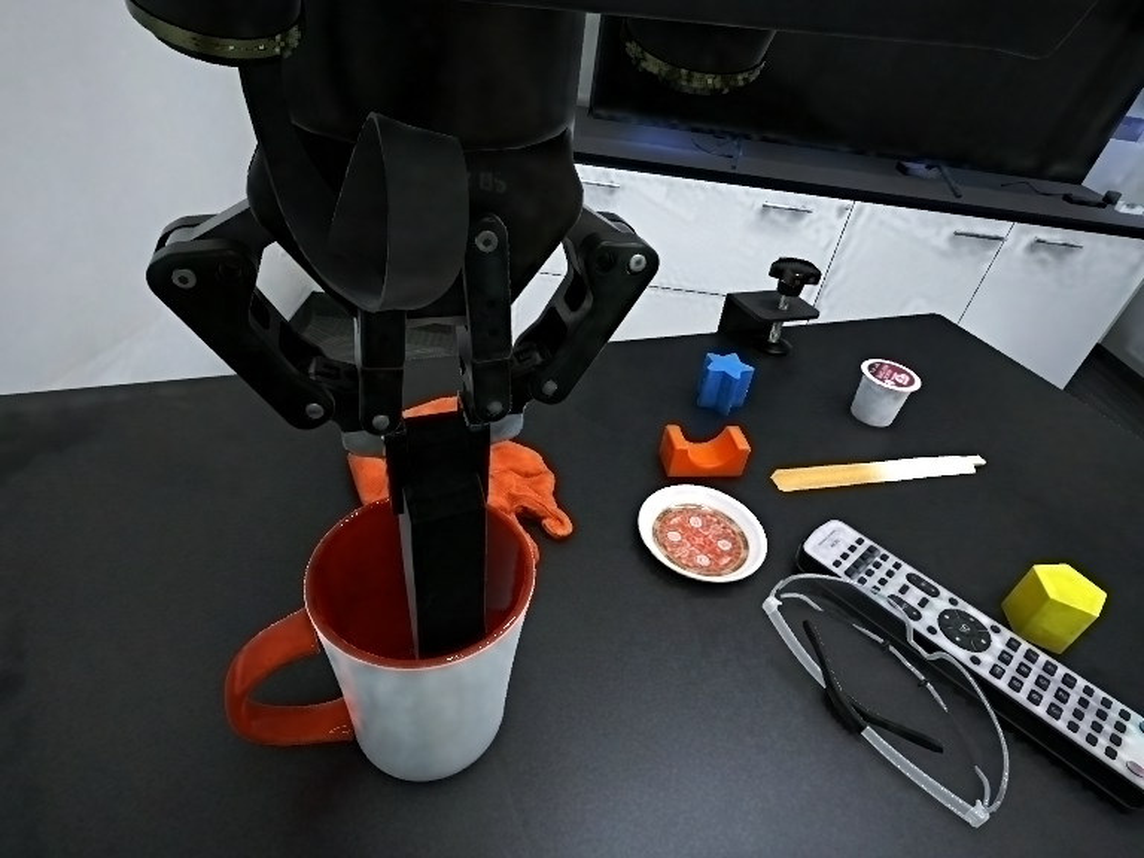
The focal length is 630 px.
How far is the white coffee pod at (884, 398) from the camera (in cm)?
57.3
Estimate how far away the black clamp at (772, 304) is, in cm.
61.1
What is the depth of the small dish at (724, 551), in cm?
40.9
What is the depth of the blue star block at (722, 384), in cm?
57.6
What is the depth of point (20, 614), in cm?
33.8
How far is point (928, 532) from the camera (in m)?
0.469
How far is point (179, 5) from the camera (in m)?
0.066
